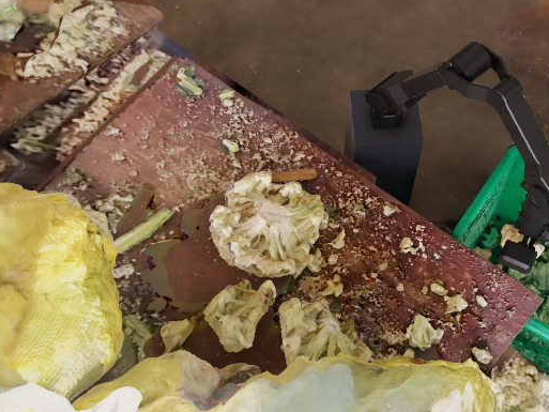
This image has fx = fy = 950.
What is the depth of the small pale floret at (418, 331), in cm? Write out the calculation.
Real span ≈ 5.8 cm
Endpoints: (408, 325), (435, 343)
Apparent span = sqrt((435 - 408)^2 + (343 - 325)^2) = 32 px
Distance from the camera = focal length * real span / apparent span = 950 * 5.8 / 32 = 172.2 cm
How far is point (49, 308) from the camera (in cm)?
160.5
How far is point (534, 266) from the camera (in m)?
2.088
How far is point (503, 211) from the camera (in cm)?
218.1
